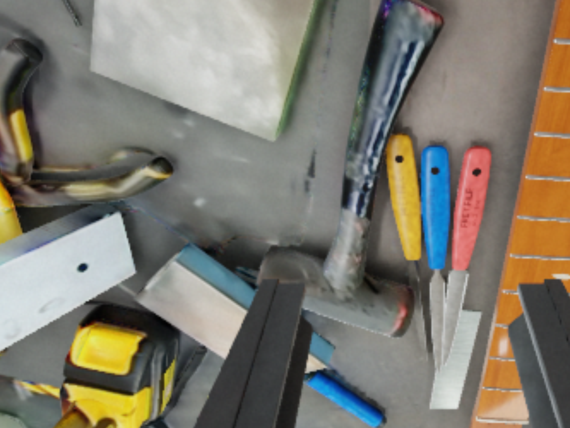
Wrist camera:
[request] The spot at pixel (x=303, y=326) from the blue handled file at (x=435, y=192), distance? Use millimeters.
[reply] 149 millimeters or so.
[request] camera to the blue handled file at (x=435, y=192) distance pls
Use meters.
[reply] Somewhere near 0.246 meters.
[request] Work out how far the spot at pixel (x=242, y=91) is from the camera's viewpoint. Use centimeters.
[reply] It's about 24.0 centimeters away.
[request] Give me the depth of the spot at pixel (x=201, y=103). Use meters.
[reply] That's 0.250 meters.
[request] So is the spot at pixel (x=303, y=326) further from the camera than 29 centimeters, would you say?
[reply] No
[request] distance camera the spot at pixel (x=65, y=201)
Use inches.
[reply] Around 12.0 inches.
